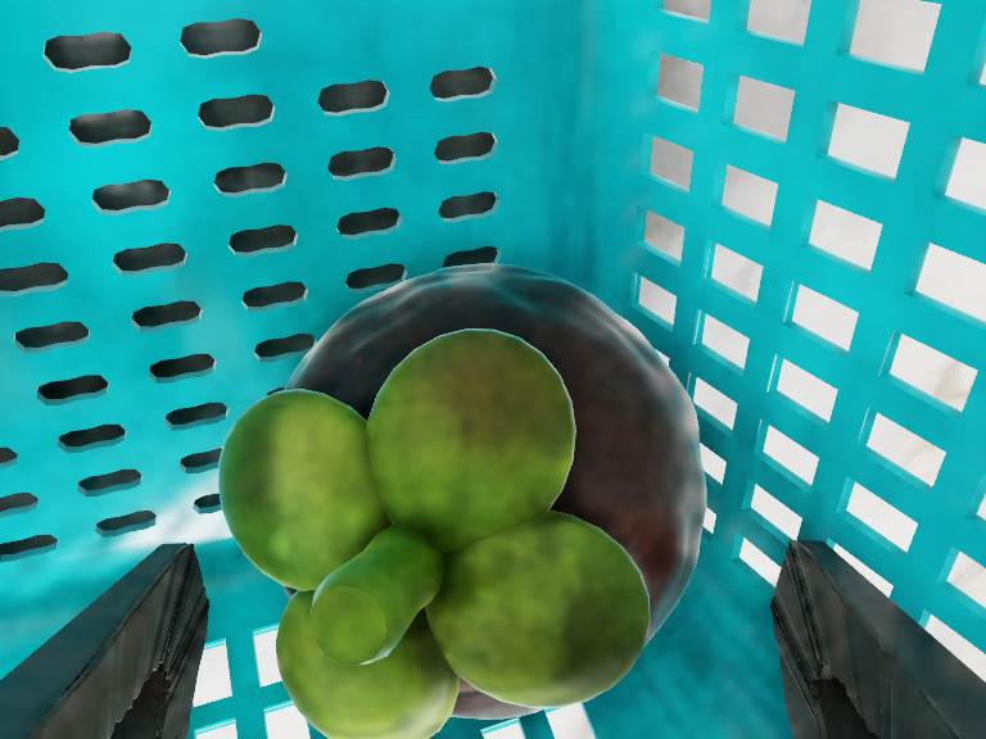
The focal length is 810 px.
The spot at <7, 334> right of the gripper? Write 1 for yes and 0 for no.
0
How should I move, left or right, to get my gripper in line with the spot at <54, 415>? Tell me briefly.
Left.
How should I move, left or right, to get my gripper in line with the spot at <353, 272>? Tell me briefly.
Looks like left.
